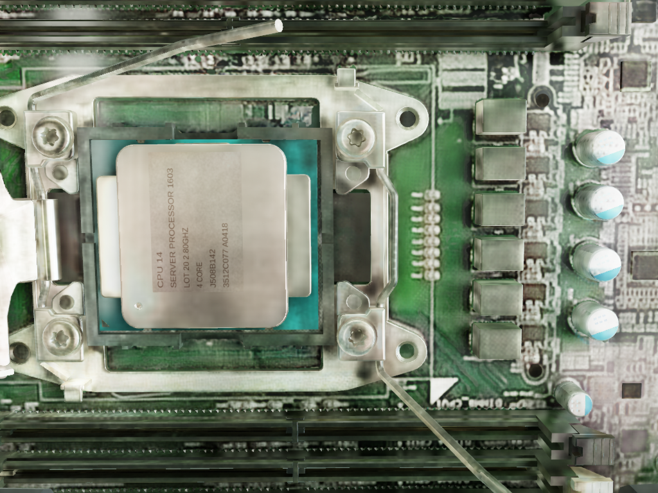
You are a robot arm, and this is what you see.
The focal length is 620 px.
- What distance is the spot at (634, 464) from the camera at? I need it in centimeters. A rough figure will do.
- About 16 cm.
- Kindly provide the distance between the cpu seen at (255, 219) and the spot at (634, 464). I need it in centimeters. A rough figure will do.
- About 11 cm.
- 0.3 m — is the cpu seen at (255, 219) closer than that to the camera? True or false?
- True.
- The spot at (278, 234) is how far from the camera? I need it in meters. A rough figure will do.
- About 0.14 m.
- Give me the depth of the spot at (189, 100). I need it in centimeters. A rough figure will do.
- About 15 cm.
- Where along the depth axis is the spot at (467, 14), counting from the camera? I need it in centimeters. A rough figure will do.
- About 15 cm.
